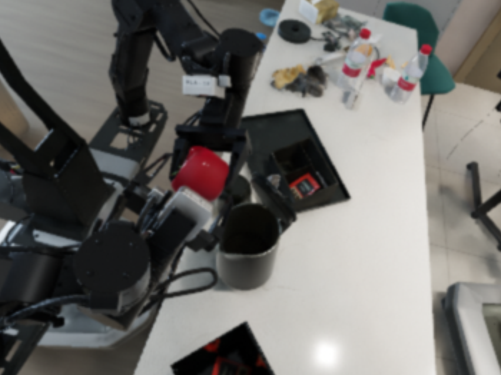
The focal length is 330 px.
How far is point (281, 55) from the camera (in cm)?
121.5
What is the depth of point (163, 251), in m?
0.334
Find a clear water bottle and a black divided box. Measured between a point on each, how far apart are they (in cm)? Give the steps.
Clear water bottle: pixel (420, 66), depth ≈ 105.3 cm
Black divided box: pixel (299, 159), depth ≈ 91.0 cm
Difference across the image ≈ 49.4 cm
Depth difference = 105.3 - 91.0 = 14.3 cm
Distance = √(difference across the image² + depth difference²) = √(49.4² + 14.3²) = 51.4 cm
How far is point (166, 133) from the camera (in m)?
1.996
